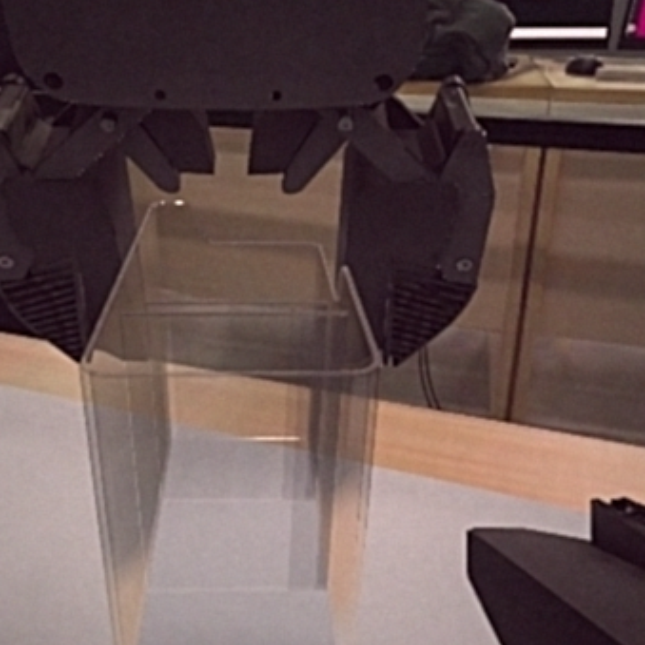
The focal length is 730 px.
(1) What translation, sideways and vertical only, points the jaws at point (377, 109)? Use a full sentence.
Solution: The lateral and vertical move bringing the gripper in line with point (377, 109) is 3.6 cm right and 8.5 cm up.
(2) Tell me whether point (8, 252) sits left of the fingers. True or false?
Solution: true
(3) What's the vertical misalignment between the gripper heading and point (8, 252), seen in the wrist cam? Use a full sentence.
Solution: Viewed through the wrist-mounted camera, point (8, 252) is displaced vertically from the gripper's boresight by 5.1 cm up.
